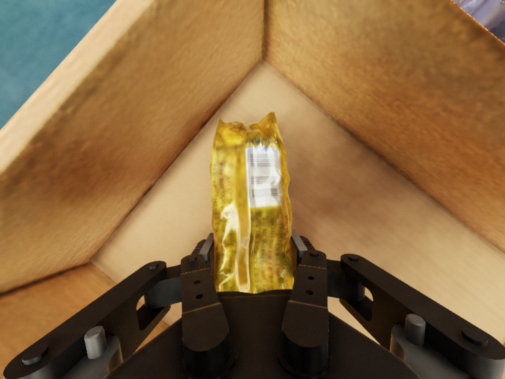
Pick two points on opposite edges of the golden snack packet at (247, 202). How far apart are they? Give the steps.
True size ~ 5.0 cm
Edge pixels: (211, 204), (290, 201)
Size in the image = sqrt((290 - 211)**2 + (204 - 201)**2) = 79 px
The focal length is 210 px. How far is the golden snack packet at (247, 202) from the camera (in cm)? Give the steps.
Depth = focal length * true size / size in the image = 210 * 5.0 / 79 = 13.3 cm
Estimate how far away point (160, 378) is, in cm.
5.1
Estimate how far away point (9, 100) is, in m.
0.192
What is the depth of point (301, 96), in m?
0.194
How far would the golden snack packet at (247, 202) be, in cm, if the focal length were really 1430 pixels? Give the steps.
Depth = focal length * true size / size in the image = 1430 * 5.0 / 79 = 90.5 cm
